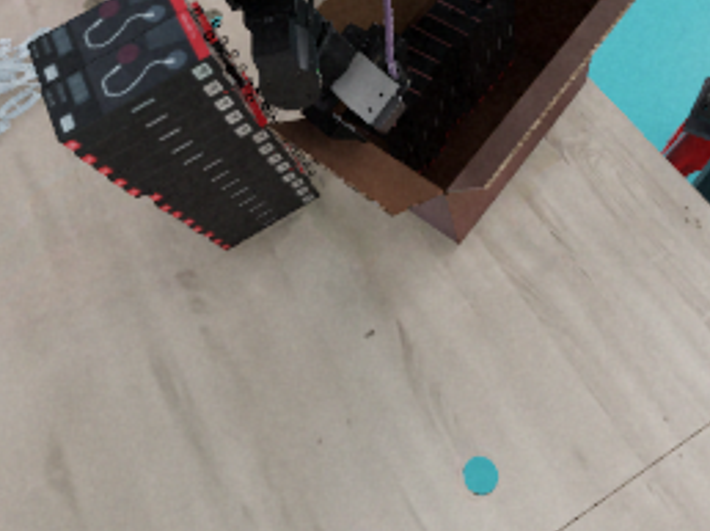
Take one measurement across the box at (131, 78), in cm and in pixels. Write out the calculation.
Actual size ≈ 8.1 cm
Opposite edges: (115, 49), (150, 112)
Apparent size = √((150 − 115)² + (112 − 49)²) = 72 px
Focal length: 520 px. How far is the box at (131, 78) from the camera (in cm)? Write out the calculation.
Depth = focal length × actual size ÷ apparent size = 520 × 8.1 ÷ 72 = 58.5 cm
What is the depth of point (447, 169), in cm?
86.2
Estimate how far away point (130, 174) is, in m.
0.627
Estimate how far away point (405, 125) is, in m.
0.733
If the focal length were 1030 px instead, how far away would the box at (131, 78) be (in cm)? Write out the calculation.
Depth = focal length × actual size ÷ apparent size = 1030 × 8.1 ÷ 72 = 115.9 cm
